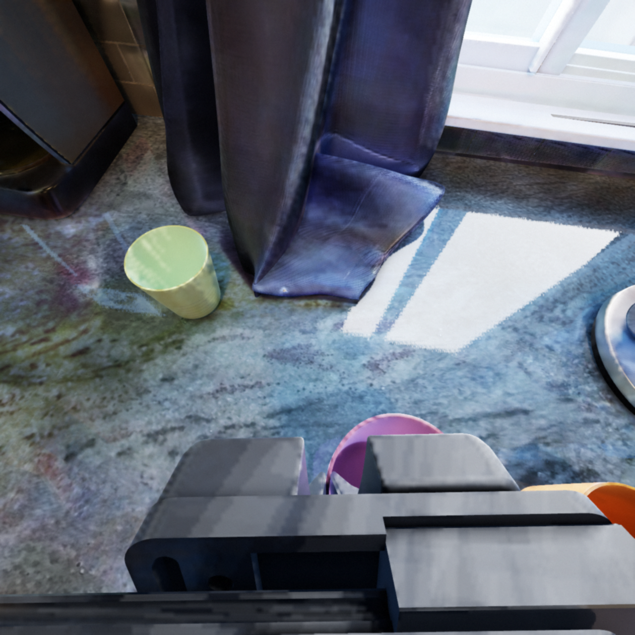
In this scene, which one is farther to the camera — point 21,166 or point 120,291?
point 21,166

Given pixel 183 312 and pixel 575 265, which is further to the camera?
pixel 575 265

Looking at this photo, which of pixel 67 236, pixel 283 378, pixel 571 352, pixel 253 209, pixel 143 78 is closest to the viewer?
pixel 253 209

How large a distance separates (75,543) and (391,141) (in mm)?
543

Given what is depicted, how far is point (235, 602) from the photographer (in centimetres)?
3.3

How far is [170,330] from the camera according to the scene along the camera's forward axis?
0.325 metres

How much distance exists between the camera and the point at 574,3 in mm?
322

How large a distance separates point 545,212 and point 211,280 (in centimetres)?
48.9

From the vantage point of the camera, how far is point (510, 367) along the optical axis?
321 mm

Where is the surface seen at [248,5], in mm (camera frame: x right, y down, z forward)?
(-46, -209, 190)

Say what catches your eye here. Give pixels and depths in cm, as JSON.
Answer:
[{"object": "window", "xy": [481, 56], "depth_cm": 38.3}, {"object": "green cup", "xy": [182, 274], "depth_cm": 33.6}]

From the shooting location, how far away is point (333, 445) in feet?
0.917

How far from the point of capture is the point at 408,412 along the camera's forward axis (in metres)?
0.296

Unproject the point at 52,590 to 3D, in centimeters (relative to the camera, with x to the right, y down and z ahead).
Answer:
(-21.1, 21.8, 22.6)

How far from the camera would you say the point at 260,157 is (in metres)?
0.252

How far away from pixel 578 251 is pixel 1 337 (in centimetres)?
73.0

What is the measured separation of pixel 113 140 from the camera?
0.437 m

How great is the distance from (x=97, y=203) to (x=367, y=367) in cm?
43.7
